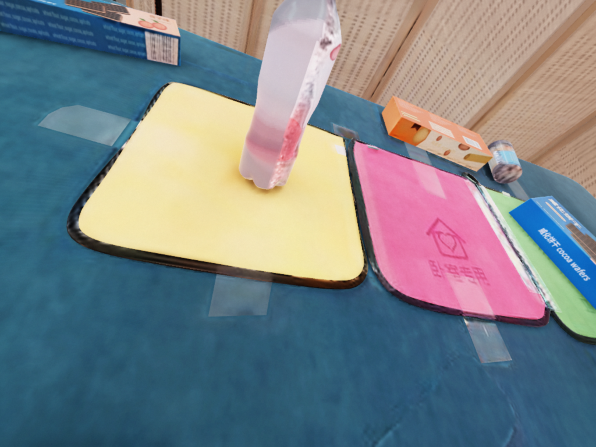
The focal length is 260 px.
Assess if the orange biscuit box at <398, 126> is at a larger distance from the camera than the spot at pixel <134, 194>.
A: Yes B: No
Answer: A
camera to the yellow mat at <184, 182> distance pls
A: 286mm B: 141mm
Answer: A
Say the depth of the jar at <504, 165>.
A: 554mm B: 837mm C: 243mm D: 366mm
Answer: A
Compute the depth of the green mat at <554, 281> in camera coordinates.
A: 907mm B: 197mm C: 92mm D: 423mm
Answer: D
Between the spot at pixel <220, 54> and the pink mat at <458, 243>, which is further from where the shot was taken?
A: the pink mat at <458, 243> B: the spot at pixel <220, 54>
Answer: B
